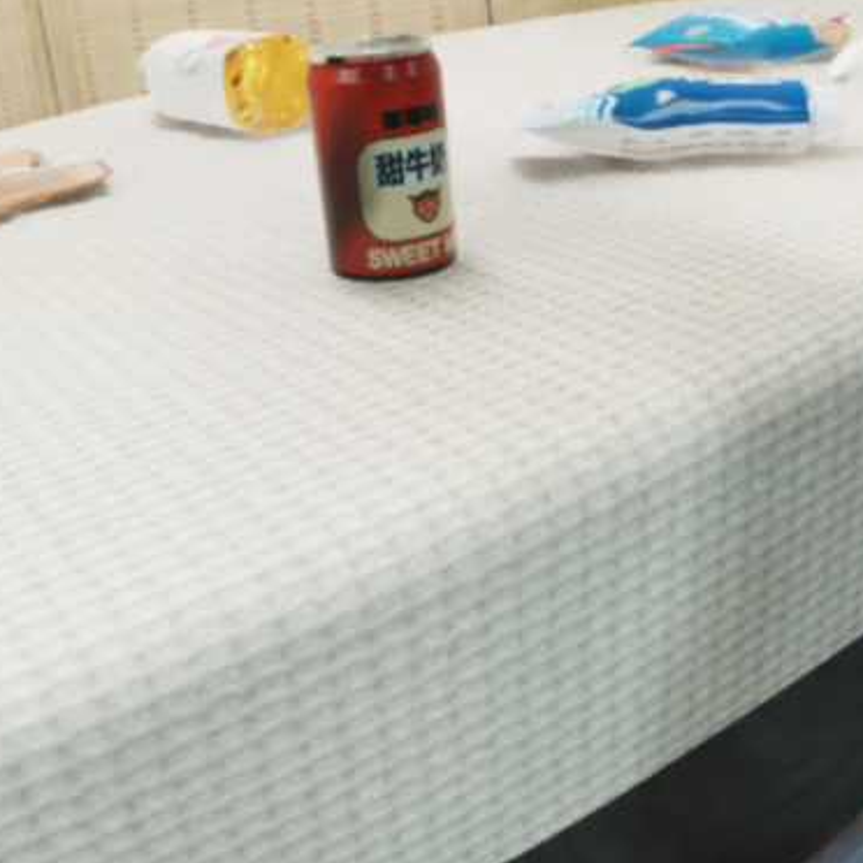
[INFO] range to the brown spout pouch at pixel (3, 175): 27 in
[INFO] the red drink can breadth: 2 in
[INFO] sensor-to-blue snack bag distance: 30 in
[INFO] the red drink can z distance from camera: 16 in
